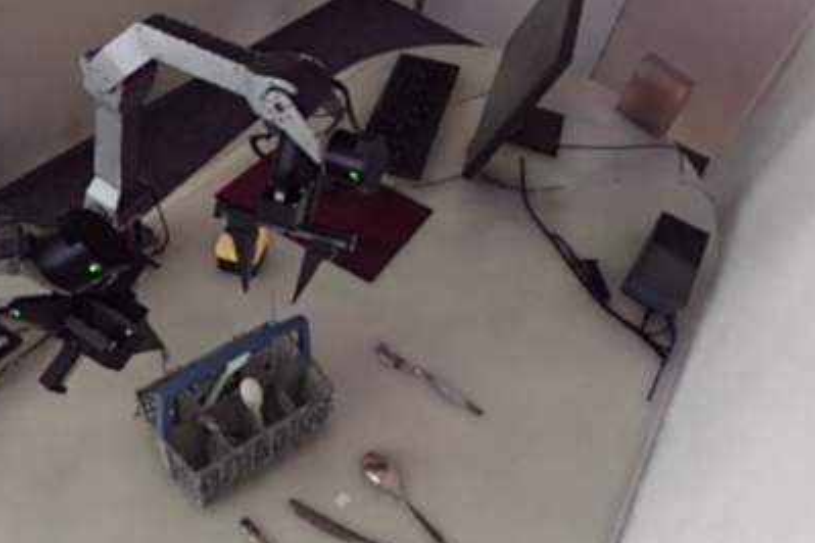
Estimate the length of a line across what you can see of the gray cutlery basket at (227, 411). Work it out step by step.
Actual size ~ 23.5 cm
Opposite edges: (161, 454), (316, 361)
Apparent size = sqrt((316 - 161)**2 + (454 - 361)**2) = 181 px
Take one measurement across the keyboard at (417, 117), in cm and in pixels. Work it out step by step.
Actual size ~ 15.8 cm
Opposite edges: (375, 103), (440, 126)
Apparent size = sqrt((440 - 375)**2 + (126 - 103)**2) = 69 px
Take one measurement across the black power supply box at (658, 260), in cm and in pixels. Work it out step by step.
Actual size ~ 12.2 cm
Opposite edges: (639, 251), (695, 279)
Apparent size = sqrt((695 - 639)**2 + (279 - 251)**2) = 63 px
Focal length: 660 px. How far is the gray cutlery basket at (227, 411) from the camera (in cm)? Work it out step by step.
Distance from the camera = focal length * actual size / apparent size = 660 * 23.5 / 181 = 85.7 cm
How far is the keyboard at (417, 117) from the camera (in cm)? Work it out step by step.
Distance from the camera = focal length * actual size / apparent size = 660 * 15.8 / 69 = 151.1 cm
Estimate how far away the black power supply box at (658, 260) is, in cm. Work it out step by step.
Distance from the camera = focal length * actual size / apparent size = 660 * 12.2 / 63 = 127.8 cm
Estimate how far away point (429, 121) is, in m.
1.52
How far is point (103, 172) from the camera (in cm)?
93.5
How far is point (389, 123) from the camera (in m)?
1.48
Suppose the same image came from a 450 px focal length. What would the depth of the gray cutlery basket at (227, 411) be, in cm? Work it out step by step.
Distance from the camera = focal length * actual size / apparent size = 450 * 23.5 / 181 = 58.4 cm
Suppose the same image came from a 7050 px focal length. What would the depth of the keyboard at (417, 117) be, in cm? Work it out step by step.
Distance from the camera = focal length * actual size / apparent size = 7050 * 15.8 / 69 = 1614.3 cm
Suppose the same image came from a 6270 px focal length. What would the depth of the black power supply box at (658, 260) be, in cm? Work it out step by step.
Distance from the camera = focal length * actual size / apparent size = 6270 * 12.2 / 63 = 1214.2 cm
